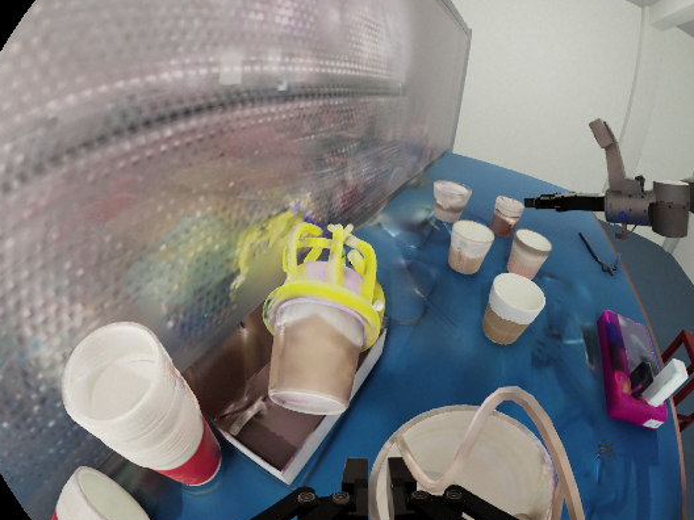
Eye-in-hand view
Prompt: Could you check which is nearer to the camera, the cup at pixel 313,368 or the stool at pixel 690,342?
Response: From the camera's viewpoint, the closer of the cup at pixel 313,368 and the stool at pixel 690,342 is the cup.

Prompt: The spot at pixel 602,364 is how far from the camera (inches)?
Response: The depth at the spot at pixel 602,364 is 10.5 inches.

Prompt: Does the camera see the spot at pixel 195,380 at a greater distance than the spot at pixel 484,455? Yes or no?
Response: Yes.

